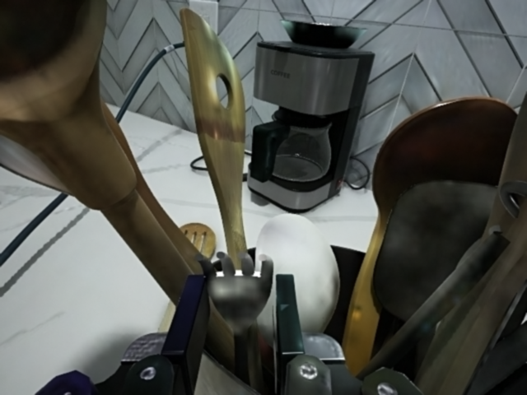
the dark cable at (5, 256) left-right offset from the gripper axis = Left by 26.5 centimetres
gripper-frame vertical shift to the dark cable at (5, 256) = Down by 10.7 centimetres
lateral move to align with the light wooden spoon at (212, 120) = Left by 2.0 centimetres
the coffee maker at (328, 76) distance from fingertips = 36.0 centimetres
